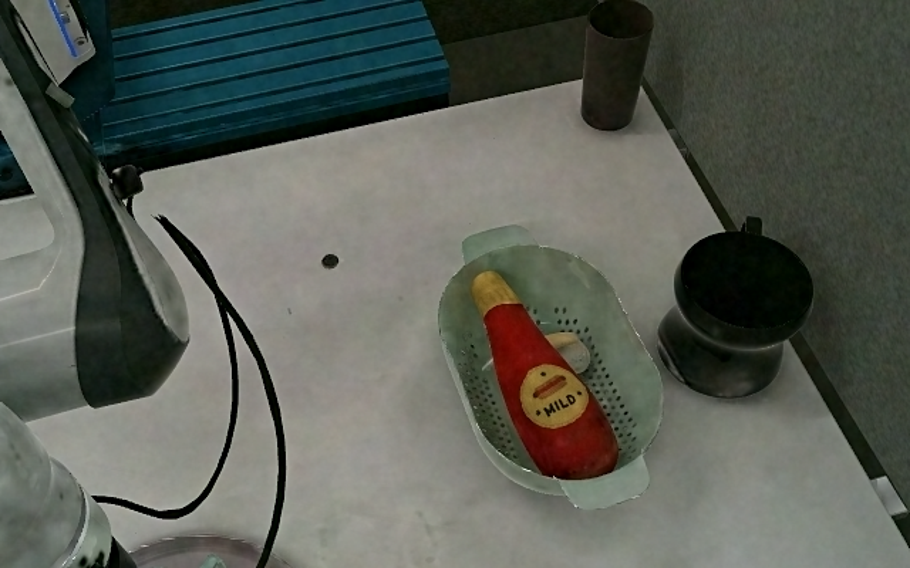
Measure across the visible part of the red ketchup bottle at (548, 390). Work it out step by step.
Actual span ≈ 7.3 cm
Edge pixels: (508, 411), (578, 376)
Span in the image = √((578 − 508)² + (411 − 376)²) = 78 px
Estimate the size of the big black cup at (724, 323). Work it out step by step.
Actual span ≈ 17.0 cm
Edge pixels: (690, 388), (771, 238)
Span in the image = √((771 − 690)² + (388 − 238)²) = 170 px
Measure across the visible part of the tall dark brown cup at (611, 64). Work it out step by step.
Actual span ≈ 7.0 cm
Edge pixels: (584, 63), (643, 67)
Span in the image = √((643 − 584)² + (67 − 63)²) = 59 px
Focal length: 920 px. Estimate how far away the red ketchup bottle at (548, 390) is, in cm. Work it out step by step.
Distance from the camera = focal length × actual span ÷ span in the image = 920 × 7.3 ÷ 78 = 86.1 cm
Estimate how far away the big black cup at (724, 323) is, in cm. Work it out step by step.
Distance from the camera = focal length × actual span ÷ span in the image = 920 × 17.0 ÷ 170 = 92.0 cm
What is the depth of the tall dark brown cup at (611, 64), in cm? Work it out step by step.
Distance from the camera = focal length × actual span ÷ span in the image = 920 × 7.0 ÷ 59 = 109.2 cm
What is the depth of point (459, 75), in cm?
210.1
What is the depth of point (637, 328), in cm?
98.8
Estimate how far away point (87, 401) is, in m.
0.531
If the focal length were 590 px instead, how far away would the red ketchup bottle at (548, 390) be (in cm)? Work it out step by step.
Distance from the camera = focal length × actual span ÷ span in the image = 590 × 7.3 ÷ 78 = 55.2 cm
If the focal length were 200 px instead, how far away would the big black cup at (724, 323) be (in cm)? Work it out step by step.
Distance from the camera = focal length × actual span ÷ span in the image = 200 × 17.0 ÷ 170 = 20.0 cm
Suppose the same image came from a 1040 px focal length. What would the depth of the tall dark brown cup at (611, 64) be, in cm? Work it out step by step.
Distance from the camera = focal length × actual span ÷ span in the image = 1040 × 7.0 ÷ 59 = 123.4 cm
